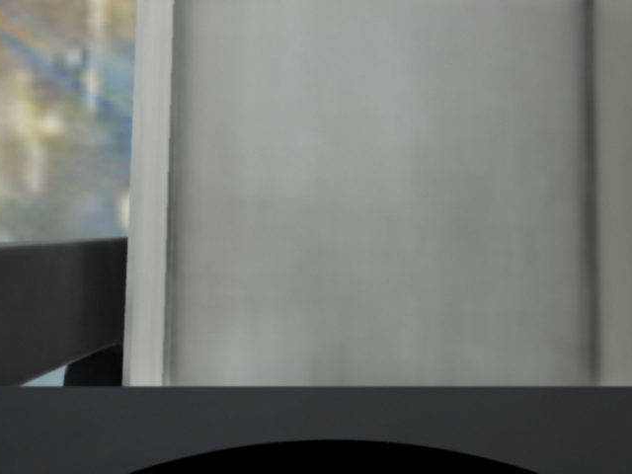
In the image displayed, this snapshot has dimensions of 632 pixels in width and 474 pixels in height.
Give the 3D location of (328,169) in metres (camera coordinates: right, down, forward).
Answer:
(0.001, -0.008, 0.107)

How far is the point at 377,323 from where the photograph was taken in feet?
0.347

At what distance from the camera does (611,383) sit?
4.05 inches

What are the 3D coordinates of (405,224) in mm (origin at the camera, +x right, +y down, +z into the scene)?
(11, -1, 107)

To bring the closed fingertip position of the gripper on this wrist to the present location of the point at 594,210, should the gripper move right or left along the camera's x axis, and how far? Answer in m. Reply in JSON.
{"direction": "right", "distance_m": 0.020}

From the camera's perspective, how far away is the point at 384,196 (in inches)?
4.22

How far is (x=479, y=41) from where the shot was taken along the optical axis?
11.0 cm

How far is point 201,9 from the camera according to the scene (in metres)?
0.107

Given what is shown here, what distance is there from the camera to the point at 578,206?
0.109 metres

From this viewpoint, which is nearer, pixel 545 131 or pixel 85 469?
pixel 85 469

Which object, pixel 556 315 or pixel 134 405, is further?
pixel 556 315

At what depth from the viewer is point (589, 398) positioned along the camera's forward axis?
0.060 feet

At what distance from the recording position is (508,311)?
0.107 meters

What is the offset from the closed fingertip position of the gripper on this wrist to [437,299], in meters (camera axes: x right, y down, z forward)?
(0.000, 0.001, 0.007)

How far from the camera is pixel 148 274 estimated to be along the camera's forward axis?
0.273ft

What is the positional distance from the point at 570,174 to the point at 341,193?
29 millimetres

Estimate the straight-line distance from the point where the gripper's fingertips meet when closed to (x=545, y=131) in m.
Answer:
0.026

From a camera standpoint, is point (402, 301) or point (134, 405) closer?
point (134, 405)

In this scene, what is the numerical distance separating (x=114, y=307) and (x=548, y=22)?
0.065 metres

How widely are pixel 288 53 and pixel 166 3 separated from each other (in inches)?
0.73

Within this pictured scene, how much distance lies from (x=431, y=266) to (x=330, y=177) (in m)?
0.016

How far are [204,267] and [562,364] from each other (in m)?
0.045

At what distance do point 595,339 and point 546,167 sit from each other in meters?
0.022

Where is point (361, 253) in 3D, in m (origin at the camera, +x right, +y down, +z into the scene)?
(0.006, 0.002, 0.106)
